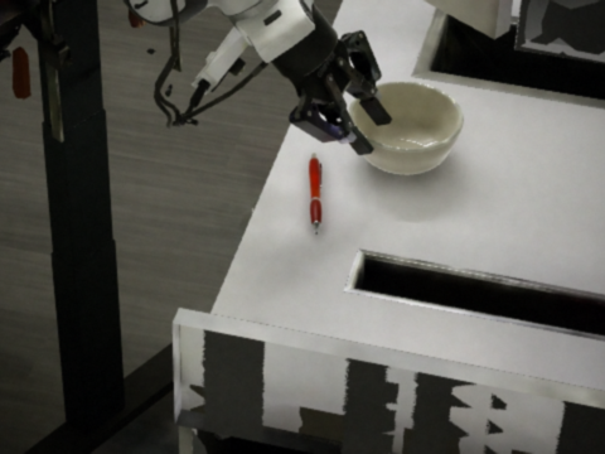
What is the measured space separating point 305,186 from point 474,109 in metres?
0.25

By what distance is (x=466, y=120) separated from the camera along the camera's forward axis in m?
2.18

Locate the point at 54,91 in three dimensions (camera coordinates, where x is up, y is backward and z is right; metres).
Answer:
(0.166, -2.252, -0.304)

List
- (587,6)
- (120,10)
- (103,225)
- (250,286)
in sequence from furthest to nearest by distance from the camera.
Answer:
(120,10), (103,225), (250,286), (587,6)

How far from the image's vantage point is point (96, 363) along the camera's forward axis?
2.76 metres

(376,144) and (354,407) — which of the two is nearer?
(354,407)

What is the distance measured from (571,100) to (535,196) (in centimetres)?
19.2

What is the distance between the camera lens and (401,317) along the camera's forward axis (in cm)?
192.2

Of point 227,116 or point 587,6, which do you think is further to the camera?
point 227,116

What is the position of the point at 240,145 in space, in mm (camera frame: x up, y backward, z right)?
(156, -3523, -120)

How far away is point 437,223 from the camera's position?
2.04 metres

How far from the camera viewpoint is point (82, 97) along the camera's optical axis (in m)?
2.45

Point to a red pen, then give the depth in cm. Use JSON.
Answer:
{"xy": [316, 186], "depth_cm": 206.3}

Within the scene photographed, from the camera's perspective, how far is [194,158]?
349.0cm

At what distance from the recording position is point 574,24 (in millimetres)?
1437

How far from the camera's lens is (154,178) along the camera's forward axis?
3441 millimetres

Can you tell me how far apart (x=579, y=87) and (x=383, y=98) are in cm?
35.6

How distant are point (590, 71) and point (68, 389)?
0.96 metres
